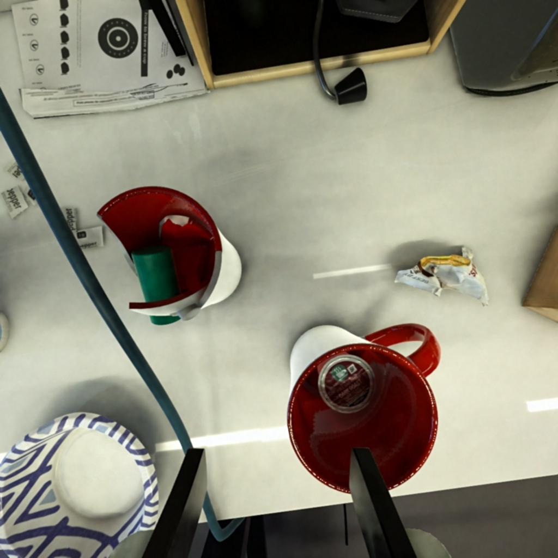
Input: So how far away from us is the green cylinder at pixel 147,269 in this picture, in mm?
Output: 174 millimetres
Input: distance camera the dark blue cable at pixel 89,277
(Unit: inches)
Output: 5.6 inches
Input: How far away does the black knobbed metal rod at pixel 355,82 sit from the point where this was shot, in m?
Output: 0.242 metres
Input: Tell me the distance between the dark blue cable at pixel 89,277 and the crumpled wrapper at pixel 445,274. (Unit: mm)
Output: 291 millimetres
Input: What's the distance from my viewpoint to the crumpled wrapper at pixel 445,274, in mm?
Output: 229 millimetres
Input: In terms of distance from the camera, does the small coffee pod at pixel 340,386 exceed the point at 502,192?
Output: no
